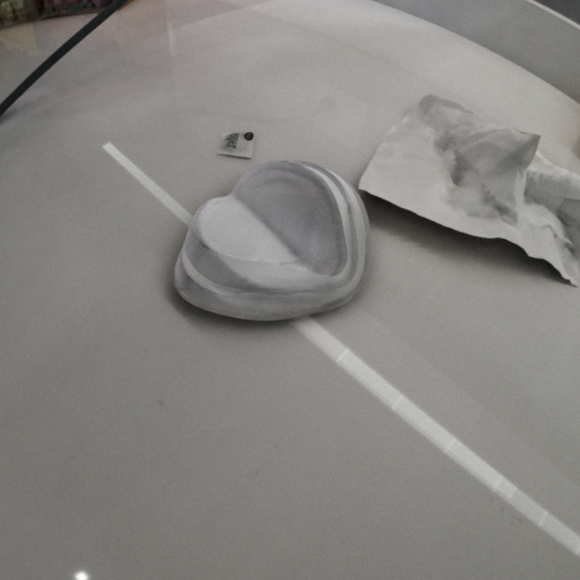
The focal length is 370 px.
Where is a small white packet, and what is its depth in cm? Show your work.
Pixel: (238, 144)
Opposite edges: (220, 141), (253, 145)
Span in the image = sqrt((253 - 220)^2 + (145 - 141)^2) = 33 px
Real span ≈ 2.3 cm
Distance from the camera = focal length * real span / span in the image = 370 * 2.3 / 33 = 25.8 cm
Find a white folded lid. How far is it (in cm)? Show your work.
Pixel: (300, 258)
Opposite edges: (185, 240), (371, 240)
Span in the image = 371 - 185 = 186 px
Real span ≈ 8.8 cm
Distance from the camera = focal length * real span / span in the image = 370 * 8.8 / 186 = 17.5 cm
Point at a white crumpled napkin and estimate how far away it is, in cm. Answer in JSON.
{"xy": [482, 158], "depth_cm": 19.6}
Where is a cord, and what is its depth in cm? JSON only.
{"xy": [28, 82], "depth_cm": 27.3}
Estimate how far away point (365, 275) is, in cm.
16.6
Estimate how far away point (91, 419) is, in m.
0.135
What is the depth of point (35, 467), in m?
0.119
